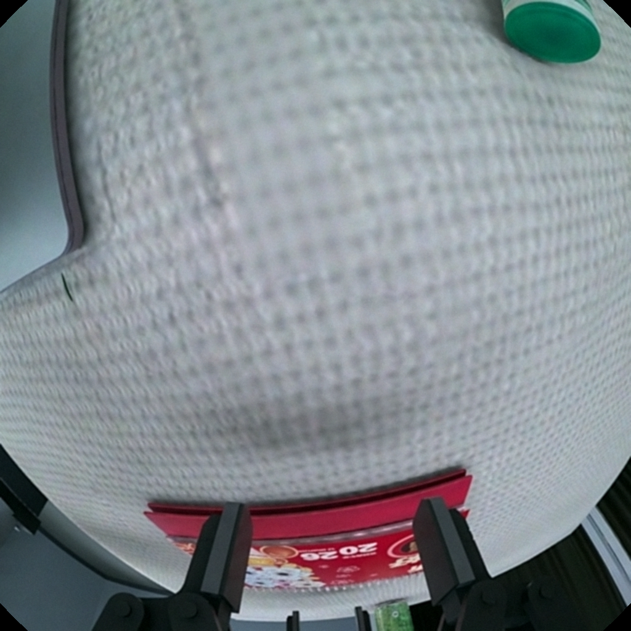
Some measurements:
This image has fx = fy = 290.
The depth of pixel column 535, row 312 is 11 cm.
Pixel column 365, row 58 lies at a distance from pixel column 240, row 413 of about 14 cm.
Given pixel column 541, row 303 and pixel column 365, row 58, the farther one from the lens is pixel column 541, row 303.
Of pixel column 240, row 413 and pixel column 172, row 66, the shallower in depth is pixel column 172, row 66.
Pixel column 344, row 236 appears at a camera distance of 9 cm.
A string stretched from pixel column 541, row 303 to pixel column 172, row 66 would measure 18 cm.
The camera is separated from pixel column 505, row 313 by 11 cm.
